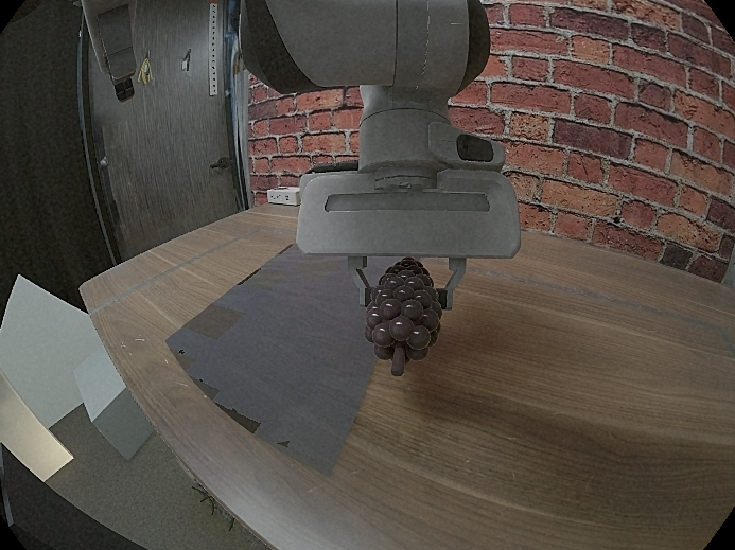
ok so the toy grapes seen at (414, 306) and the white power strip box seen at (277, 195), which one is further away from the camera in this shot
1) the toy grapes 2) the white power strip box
2
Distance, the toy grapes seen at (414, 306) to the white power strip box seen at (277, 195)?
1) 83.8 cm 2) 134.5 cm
1
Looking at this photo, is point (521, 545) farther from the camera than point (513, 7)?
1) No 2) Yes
1
